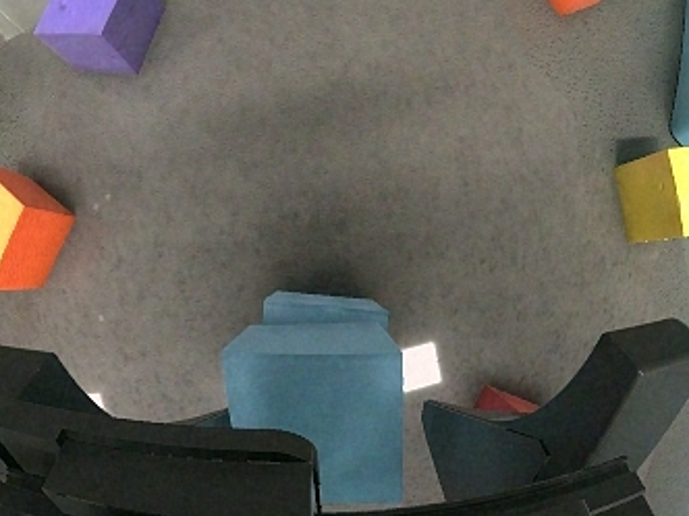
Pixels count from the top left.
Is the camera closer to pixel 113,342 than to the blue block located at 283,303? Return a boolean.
false
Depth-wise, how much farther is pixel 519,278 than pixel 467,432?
15 cm
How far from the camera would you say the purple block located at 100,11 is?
18 cm
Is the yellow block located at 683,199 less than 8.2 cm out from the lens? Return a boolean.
false
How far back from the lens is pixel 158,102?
24 cm
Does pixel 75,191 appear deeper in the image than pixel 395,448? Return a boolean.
true
